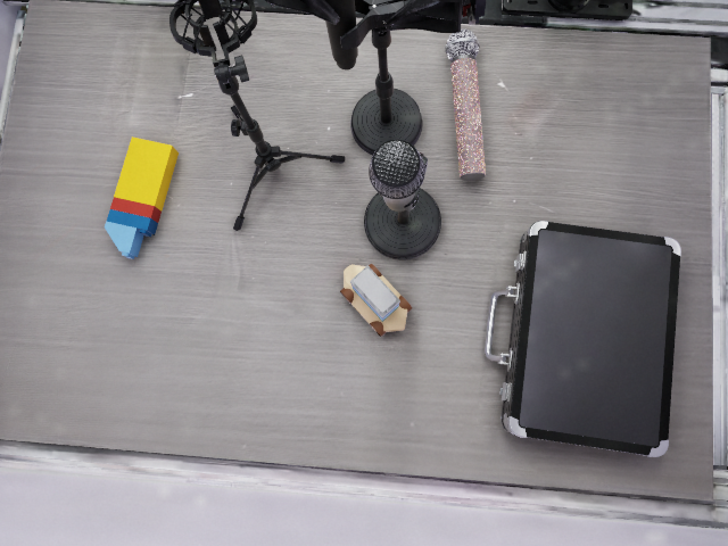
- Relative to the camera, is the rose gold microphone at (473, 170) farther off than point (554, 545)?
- Yes.
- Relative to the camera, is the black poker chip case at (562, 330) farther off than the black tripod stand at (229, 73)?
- Yes.
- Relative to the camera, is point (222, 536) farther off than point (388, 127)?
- No.
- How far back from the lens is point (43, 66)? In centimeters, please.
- Relative to the camera, point (43, 66) sits at a depth of 103.2 cm.
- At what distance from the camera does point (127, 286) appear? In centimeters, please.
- Point (127, 286) sits 96.7 cm from the camera.
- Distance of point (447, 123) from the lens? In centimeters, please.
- Point (447, 123) lies at roughly 99.5 cm from the camera.
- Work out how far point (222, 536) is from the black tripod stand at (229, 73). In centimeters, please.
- The straight-line distance between point (222, 536) and the black tripod stand at (229, 73) is 48.1 cm.
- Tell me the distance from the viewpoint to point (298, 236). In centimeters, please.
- The distance between the lens and point (298, 236) is 97.2 cm.
